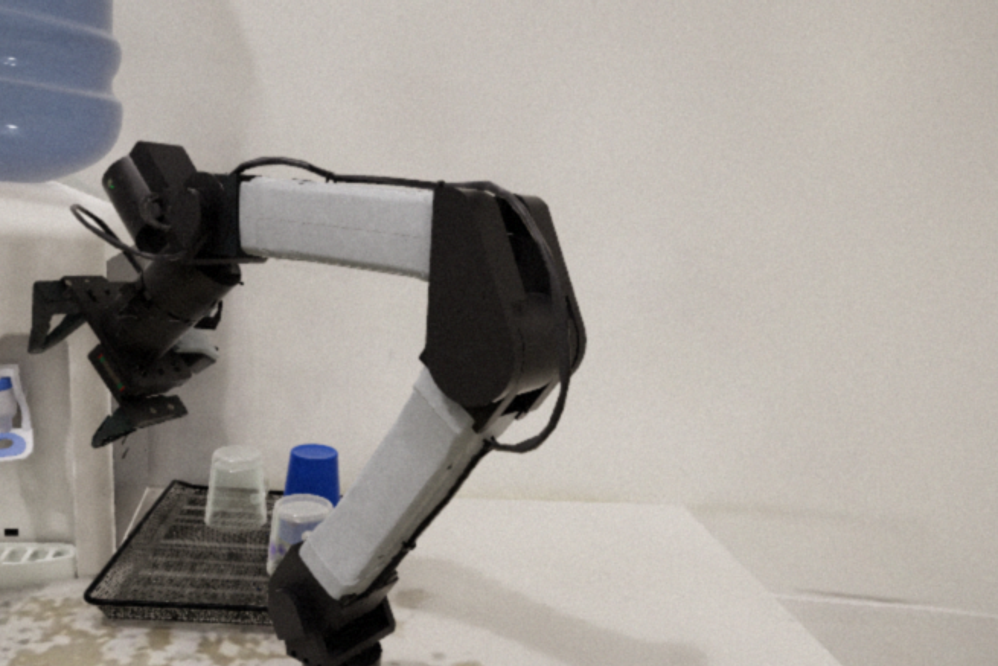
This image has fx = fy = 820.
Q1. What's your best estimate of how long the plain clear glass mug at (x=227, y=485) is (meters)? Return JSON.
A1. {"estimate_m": 0.105}

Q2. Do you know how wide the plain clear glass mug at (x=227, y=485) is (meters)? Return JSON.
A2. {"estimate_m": 0.069}

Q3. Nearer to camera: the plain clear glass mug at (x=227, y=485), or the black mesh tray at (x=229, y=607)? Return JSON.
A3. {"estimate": "black mesh tray"}

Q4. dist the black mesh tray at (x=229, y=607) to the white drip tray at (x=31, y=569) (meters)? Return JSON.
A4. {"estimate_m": 0.224}

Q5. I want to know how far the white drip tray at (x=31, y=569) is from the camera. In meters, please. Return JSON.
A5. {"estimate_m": 0.819}

